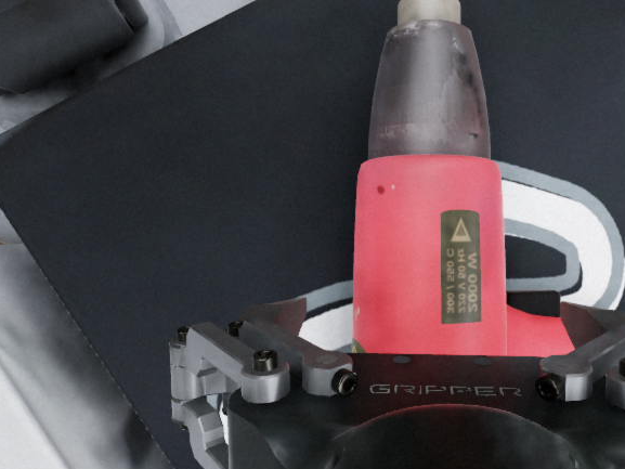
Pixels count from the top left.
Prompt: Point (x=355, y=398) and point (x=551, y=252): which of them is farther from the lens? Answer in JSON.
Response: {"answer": "point (x=551, y=252)"}

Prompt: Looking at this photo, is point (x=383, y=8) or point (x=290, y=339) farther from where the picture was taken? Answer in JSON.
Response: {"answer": "point (x=383, y=8)"}

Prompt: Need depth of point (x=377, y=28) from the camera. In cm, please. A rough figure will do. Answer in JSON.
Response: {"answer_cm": 30}

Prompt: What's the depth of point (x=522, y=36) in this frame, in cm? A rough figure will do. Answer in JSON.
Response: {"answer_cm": 31}

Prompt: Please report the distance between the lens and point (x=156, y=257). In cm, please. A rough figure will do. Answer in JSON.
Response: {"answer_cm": 30}

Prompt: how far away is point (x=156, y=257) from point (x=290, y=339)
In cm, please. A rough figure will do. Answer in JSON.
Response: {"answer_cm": 18}

